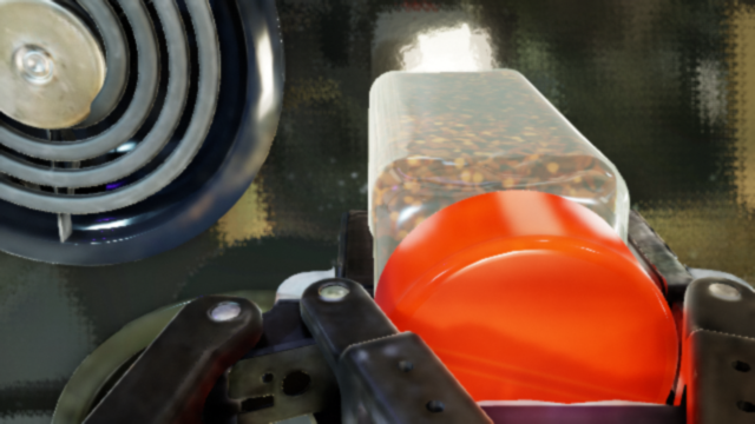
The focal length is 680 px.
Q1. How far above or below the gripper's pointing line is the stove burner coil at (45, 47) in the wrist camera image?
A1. up by 2.9 centimeters

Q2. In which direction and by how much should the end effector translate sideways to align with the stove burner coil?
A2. left by 15.4 centimeters

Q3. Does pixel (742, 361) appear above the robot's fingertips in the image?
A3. no

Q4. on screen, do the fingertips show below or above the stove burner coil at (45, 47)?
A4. below

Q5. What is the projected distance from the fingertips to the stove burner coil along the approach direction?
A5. 11.1 centimeters

